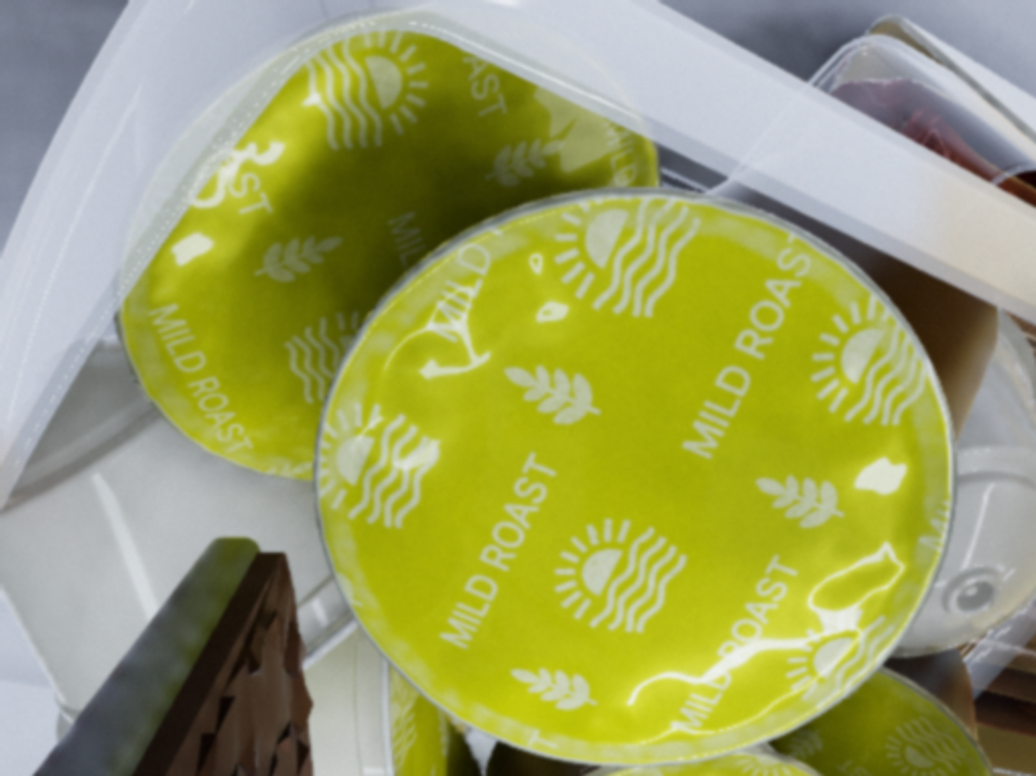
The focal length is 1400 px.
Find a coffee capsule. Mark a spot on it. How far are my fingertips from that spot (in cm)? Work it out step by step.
Where the fingertips would meet: pixel (701, 689), depth ~ 11.3 cm
Coffee capsule: pixel (535, 502), depth ~ 11.3 cm
Ahead = object depth - fingertip depth = 11.3 - 11.3 = 0.0 cm
Right of the fingertips ~ -1.3 cm
Down from the fingertips ~ -1.5 cm
Total distance = sqrt(ahead**2 + right**2 + down**2) = sqrt(0.0**2 + (-1.3)**2 + (-1.5)**2) = 2.0 cm
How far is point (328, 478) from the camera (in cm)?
11.4
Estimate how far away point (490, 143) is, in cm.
12.4
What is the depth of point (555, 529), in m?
0.11
